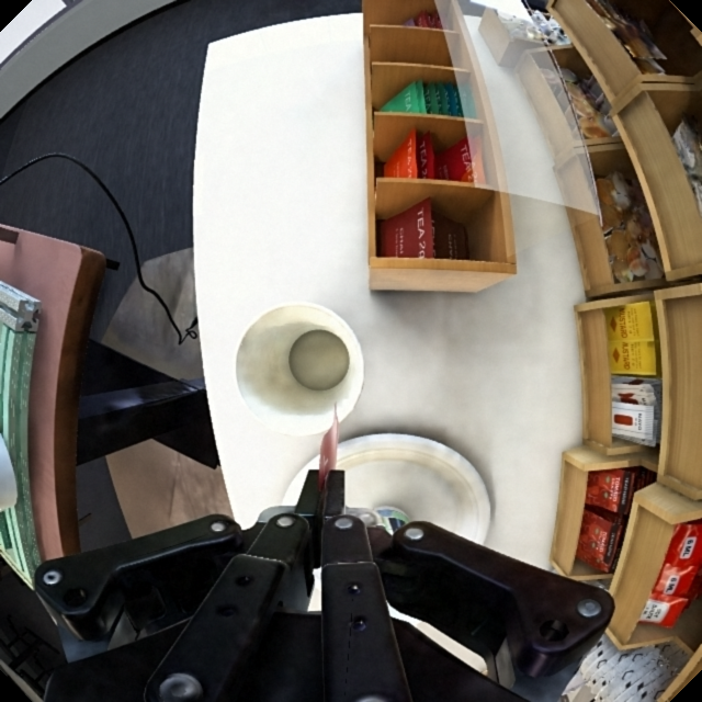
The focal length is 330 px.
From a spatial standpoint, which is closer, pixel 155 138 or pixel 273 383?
pixel 273 383

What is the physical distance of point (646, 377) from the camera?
0.770 ft

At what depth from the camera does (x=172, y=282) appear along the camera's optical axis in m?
1.21

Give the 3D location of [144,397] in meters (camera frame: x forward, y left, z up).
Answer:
(0.589, 0.436, -0.098)

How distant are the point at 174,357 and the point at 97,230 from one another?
83.6 centimetres

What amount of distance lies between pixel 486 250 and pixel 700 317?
0.19 meters

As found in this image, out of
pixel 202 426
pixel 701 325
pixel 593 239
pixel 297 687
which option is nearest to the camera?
pixel 297 687

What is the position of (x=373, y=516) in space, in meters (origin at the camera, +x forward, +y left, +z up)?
(0.093, -0.007, -0.052)

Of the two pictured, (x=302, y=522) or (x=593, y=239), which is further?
(x=593, y=239)

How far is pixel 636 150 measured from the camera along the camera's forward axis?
167 mm

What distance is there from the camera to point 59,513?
0.960 feet

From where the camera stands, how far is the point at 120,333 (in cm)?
122.5

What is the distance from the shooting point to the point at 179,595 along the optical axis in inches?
2.58

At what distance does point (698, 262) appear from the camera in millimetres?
139

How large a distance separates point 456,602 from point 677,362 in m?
0.25

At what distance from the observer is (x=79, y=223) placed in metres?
1.22

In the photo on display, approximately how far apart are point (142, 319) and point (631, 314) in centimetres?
154.1
